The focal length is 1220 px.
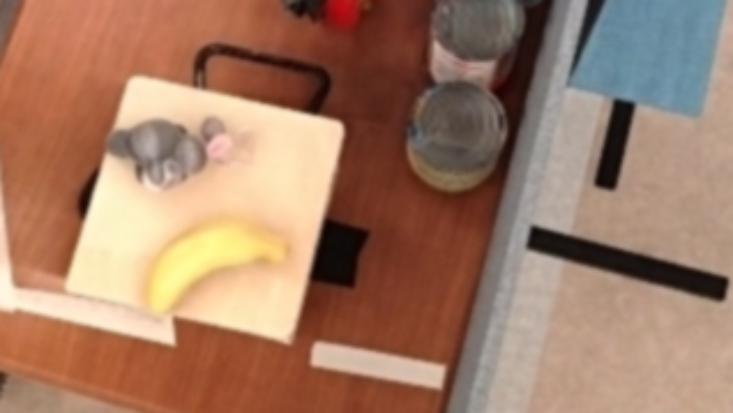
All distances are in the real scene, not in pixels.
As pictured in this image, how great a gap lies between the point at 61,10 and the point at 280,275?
0.307 m

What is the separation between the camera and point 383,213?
0.891 metres

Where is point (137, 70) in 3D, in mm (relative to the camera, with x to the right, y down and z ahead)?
(-175, -103, 918)

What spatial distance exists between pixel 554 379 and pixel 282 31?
745mm

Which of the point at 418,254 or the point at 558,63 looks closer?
the point at 558,63

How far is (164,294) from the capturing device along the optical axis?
75.5cm

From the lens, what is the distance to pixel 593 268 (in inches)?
61.02

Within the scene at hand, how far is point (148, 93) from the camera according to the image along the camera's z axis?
0.807 metres

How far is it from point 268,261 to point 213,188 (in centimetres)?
6.1

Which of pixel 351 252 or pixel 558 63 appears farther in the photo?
pixel 351 252

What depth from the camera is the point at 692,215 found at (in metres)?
1.563

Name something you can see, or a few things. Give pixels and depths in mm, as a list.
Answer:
- can [441, 153]: 849 mm
- yellow banana toy [187, 252]: 753 mm
- sliding drawer [257, 58]: 873 mm
- grey toy [180, 153]: 762 mm

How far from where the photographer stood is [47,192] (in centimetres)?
89.8

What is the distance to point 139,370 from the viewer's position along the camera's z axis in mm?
868

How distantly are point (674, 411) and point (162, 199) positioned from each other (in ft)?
2.980

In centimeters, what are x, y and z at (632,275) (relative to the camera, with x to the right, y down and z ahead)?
(32.1, 8.3, 152.9)

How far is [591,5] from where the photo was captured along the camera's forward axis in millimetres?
815
